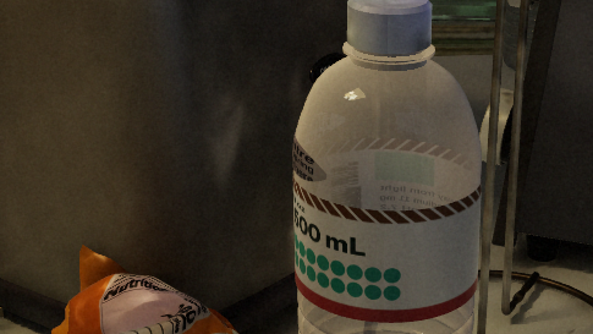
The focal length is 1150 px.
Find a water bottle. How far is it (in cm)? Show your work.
Location: (386, 330)
Edge pixels: (294, 261), (478, 261)
Apparent span = 478 - 294 = 184 px
Physical span ≈ 6.1 cm
Depth = focal length * physical span / apparent span = 1150 * 6.1 / 184 = 38.1 cm
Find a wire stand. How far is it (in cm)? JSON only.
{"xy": [490, 152], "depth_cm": 50.2}
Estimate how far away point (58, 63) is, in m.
0.49
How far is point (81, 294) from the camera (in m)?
0.48
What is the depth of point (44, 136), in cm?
50.4
